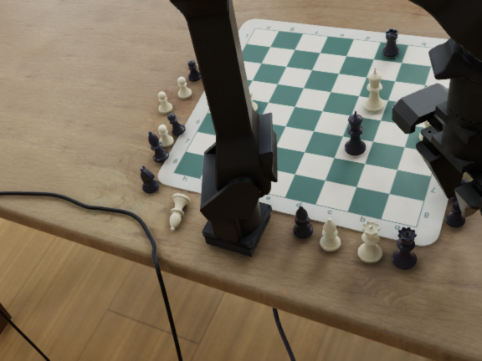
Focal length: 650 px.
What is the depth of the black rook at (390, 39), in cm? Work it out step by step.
Real size ≈ 3.9 cm
Edge pixels: (390, 28), (390, 56)
Size in the image = 56 − 28 = 28 px
Distance from the camera = focal length × real size / size in the image = 650 × 3.9 / 28 = 90.5 cm
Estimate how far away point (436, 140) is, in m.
0.638
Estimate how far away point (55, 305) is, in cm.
167.9
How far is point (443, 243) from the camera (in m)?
0.713
